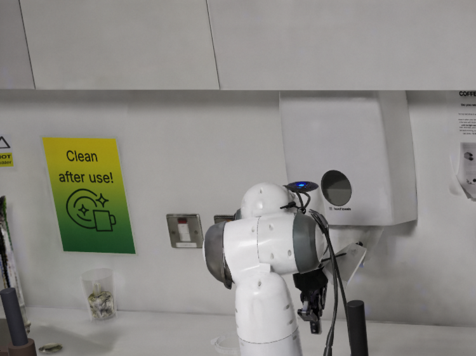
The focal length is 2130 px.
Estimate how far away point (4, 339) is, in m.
5.170
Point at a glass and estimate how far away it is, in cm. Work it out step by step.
Position in the image: (103, 305)
Edges: (96, 268), (101, 324)
Size in pixels = √((101 - 96)² + (324 - 268)²) = 56 px
Actual size ≈ 13.5 cm
Distance from the camera = focal length · actual size / size in pixels = 2130 · 13.5 / 56 = 513.5 cm
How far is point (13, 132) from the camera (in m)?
5.037
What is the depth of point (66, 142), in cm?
498.6
